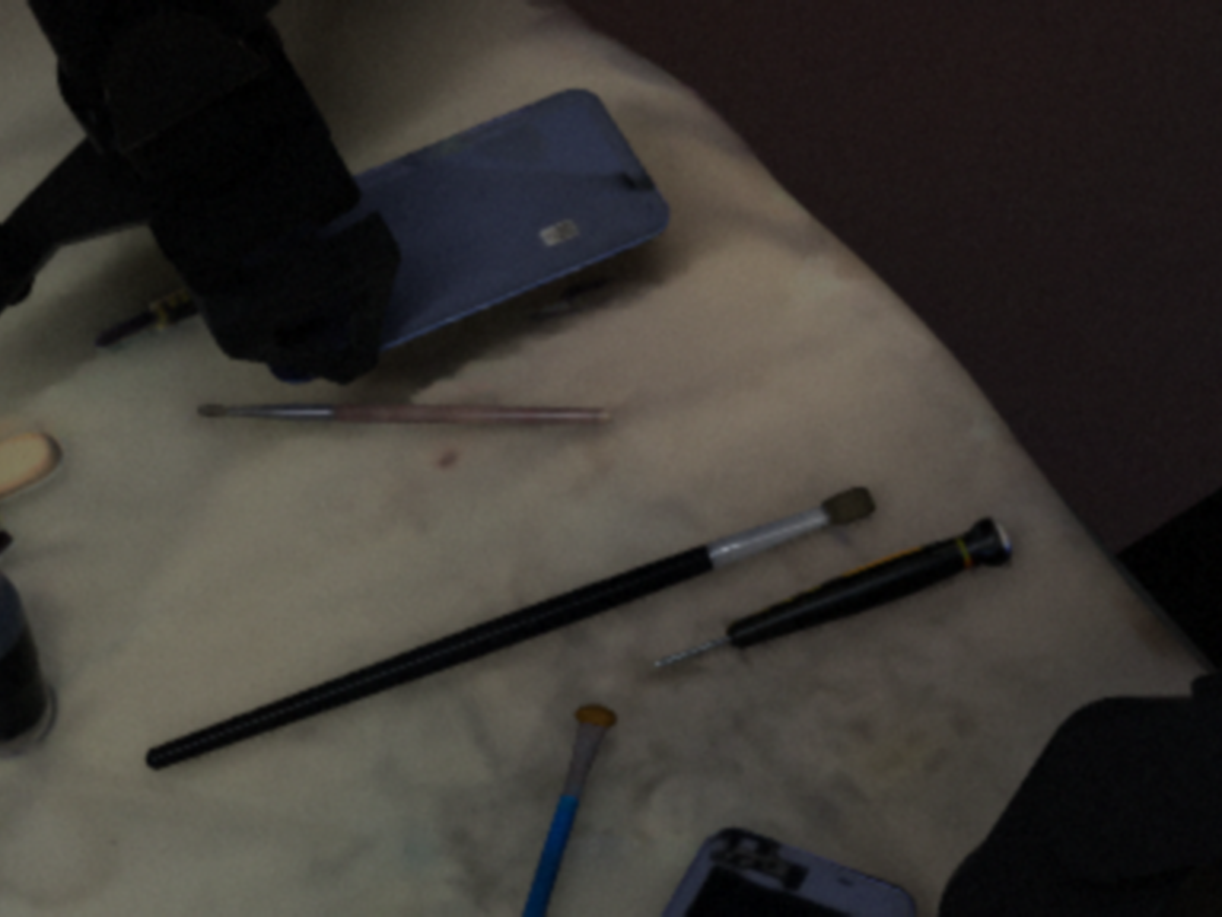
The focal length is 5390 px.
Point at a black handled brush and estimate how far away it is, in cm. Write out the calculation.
Pixel: (838, 514)
Edge pixels: (146, 761), (871, 498)
Span in pixels = sqrt((871 - 146)^2 + (761 - 498)^2) = 771 px
True span ≈ 26.7 cm
Distance from the camera = focal length * true span / span in pixels = 5390 * 26.7 / 771 = 186.7 cm
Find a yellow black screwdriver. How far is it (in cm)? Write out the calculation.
Pixel: (867, 584)
Edge pixels: (725, 633), (1008, 536)
Span in pixels = sqrt((1008 - 725)^2 + (633 - 536)^2) = 299 px
True span ≈ 10.3 cm
Distance from the camera = focal length * true span / span in pixels = 5390 * 10.3 / 299 = 185.7 cm
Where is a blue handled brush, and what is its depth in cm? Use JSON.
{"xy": [587, 749], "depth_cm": 182.5}
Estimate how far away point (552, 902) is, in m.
1.797
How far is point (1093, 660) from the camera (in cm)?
184.3
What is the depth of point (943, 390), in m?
1.919
